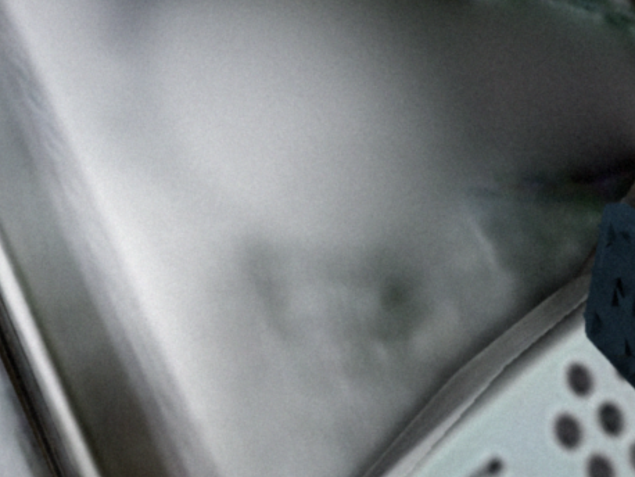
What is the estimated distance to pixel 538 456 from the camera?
0.183 metres

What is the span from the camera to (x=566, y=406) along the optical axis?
0.189 meters

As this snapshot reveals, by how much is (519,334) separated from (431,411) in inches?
1.32

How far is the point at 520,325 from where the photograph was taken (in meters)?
0.215

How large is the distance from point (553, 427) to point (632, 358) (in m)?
0.106

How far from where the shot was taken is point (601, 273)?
0.310 ft

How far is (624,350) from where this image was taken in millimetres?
88

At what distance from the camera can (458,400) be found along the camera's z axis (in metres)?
0.189

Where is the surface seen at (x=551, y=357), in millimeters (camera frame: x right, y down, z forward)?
(58, 30, 192)

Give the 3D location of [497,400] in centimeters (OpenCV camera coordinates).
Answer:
(4.3, 3.9, 18.3)

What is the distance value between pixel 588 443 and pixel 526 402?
19 millimetres

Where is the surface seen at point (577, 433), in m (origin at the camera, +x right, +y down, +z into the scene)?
(0.063, 0.048, 0.188)

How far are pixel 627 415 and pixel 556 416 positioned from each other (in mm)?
21

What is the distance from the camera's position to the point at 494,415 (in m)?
0.182

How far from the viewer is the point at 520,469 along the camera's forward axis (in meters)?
0.180

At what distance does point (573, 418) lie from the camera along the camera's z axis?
189 mm
